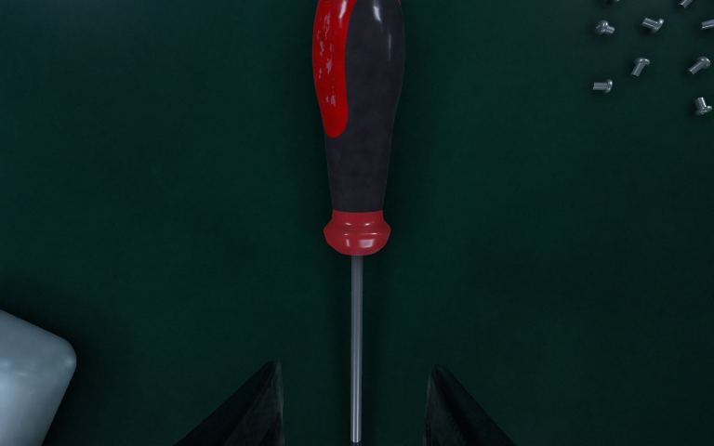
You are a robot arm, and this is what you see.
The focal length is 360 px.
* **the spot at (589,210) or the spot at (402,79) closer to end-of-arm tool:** The spot at (402,79)
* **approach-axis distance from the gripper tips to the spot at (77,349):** 6.0 centimetres
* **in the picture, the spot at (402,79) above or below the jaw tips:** Above
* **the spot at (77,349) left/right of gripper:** Left
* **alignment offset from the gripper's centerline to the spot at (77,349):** Left by 13.1 centimetres and down by 4.4 centimetres
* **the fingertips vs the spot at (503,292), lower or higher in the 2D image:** Lower
